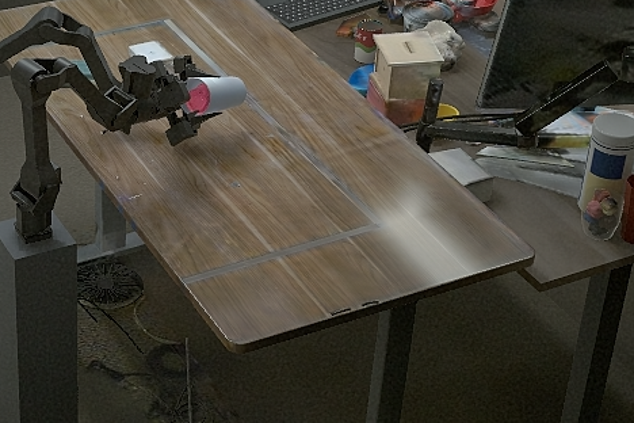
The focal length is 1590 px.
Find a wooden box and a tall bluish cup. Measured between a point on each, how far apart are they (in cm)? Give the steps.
Wooden box: at (411, 57), depth ≈ 389.8 cm
Tall bluish cup: at (228, 94), depth ≈ 360.6 cm
Gap across the image ≈ 45.8 cm
Depth gap = 389.8 - 360.6 = 29.2 cm
Total distance = √(gap across the image² + depth gap²) = √(45.8² + 29.2²) = 54.3 cm
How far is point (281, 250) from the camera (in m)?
3.360
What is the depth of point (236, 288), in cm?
324.2
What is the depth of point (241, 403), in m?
4.248
